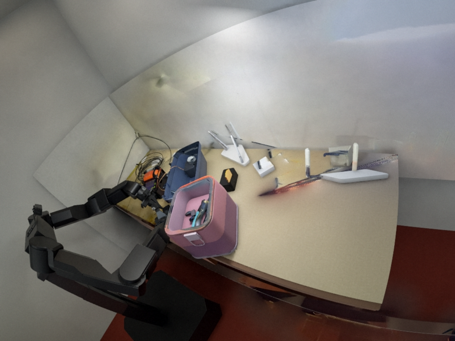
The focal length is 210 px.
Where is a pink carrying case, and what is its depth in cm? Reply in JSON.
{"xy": [225, 234], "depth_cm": 71.0}
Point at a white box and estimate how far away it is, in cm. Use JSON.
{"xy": [265, 163], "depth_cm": 97.7}
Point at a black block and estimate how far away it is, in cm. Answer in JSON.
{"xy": [227, 183], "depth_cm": 95.8}
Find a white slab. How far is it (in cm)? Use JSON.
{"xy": [237, 152], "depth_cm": 102.9}
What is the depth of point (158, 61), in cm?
105.9
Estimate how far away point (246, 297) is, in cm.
127.3
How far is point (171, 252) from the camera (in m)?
1.860
